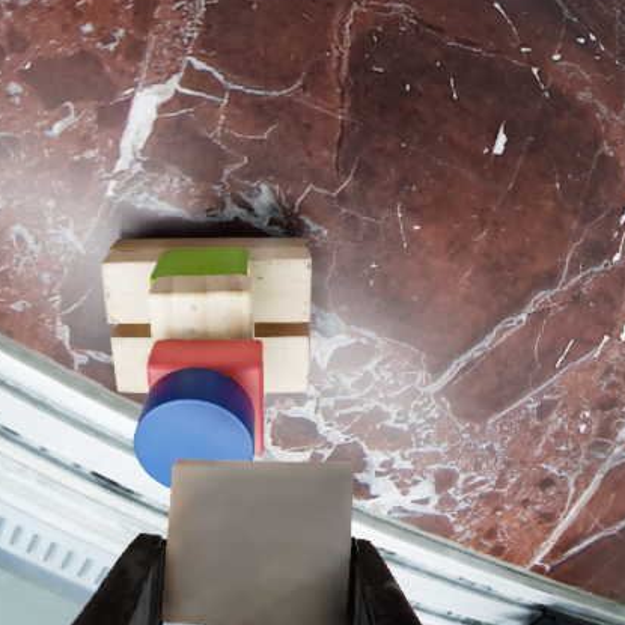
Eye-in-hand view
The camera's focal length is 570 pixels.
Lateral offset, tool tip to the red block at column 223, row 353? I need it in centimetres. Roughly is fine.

left by 1cm

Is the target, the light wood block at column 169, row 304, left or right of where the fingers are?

left

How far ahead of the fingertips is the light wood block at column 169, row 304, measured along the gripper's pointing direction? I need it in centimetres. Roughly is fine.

7cm

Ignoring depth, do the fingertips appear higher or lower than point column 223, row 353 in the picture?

lower

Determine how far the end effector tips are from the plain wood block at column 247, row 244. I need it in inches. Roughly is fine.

5in

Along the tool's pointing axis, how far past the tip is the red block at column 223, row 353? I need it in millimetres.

65mm

